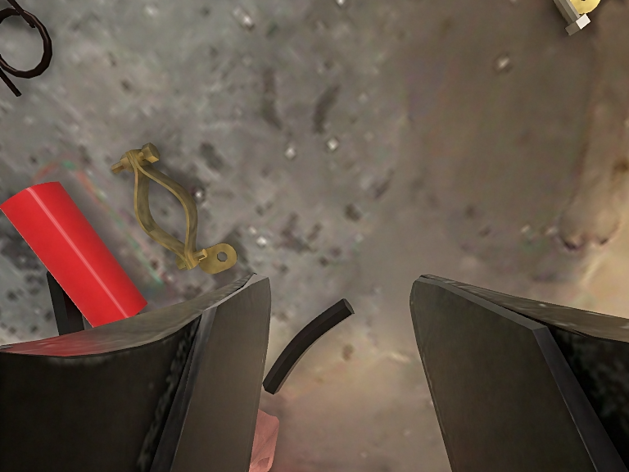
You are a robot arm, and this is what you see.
<question>Which is further into the scene, the brass clamp seen at <189, 256> or the spot at <484, 422>?</question>
<answer>The brass clamp seen at <189, 256></answer>
<question>Which is the far one, the red handled screwdriver seen at <76, 256> or the spot at <105, 467>?</question>
<answer>The red handled screwdriver seen at <76, 256></answer>
<question>Compute the depth of the spot at <52, 265> in camera coordinates.</question>
<answer>Approximately 17.7 cm</answer>
